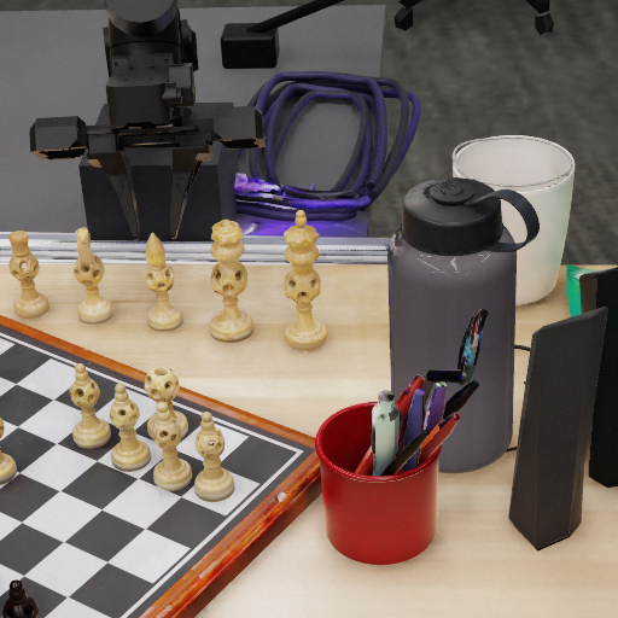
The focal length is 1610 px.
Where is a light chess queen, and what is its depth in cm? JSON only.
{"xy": [229, 324], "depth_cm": 133.2}
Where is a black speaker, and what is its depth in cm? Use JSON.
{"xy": [547, 517], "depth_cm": 109.3}
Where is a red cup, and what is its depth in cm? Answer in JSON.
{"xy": [360, 518], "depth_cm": 107.7}
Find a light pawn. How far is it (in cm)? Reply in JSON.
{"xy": [123, 413], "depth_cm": 115.8}
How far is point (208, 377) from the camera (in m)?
1.30
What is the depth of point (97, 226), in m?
1.65
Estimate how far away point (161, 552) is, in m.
1.09
